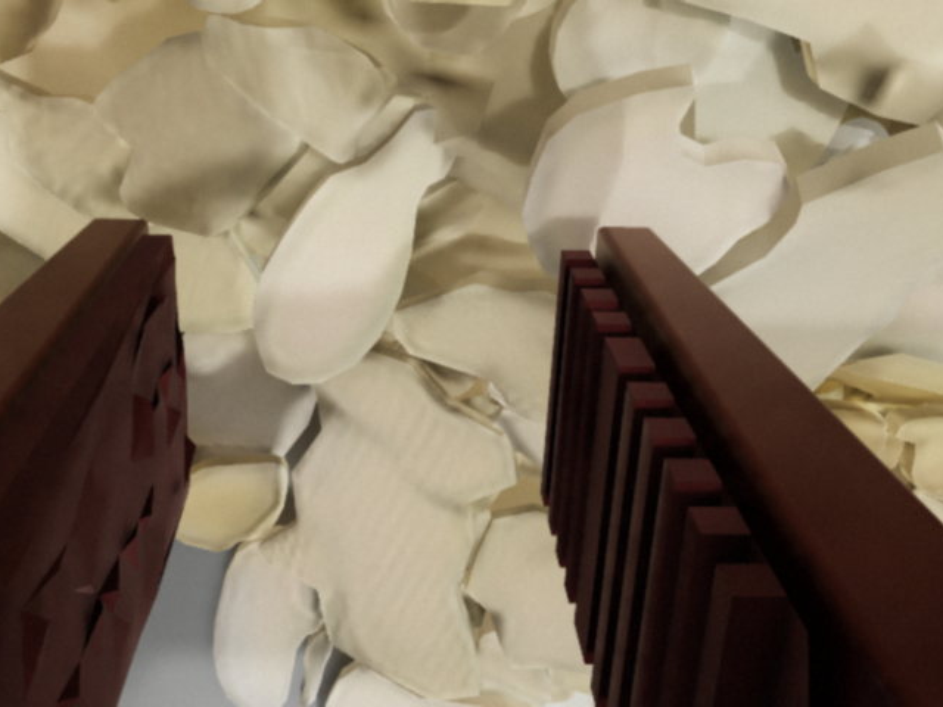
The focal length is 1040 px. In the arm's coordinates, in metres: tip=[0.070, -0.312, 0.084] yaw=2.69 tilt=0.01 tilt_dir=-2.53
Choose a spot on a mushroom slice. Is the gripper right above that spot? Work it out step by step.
Mushroom slice: at (352, 287)
Where the gripper would land: (375, 224)
Error right in the picture ≈ -0.002 m
Error up in the picture ≈ -0.007 m
Picture right, in the arm's axes = (cos(yaw), sin(yaw)) = (cos(2.69), sin(2.69)) = (-0.900, 0.436)
Picture up, in the arm's axes = (-sin(yaw), cos(yaw)) = (-0.436, -0.900)
Move = error right × picture right + error up × picture up = -0.002 × (-0.900, 0.436) + (-0.007) × (-0.436, -0.900) = (0.005, 0.005) m
New position = tip + move = (0.070, -0.312) + (0.005, 0.005) = (0.075, -0.307) m
Length of the move = √(0.005² + 0.005²) = 0.007 m
Lined up (within 0.02 m)? 0.007 < 0.02, so yes
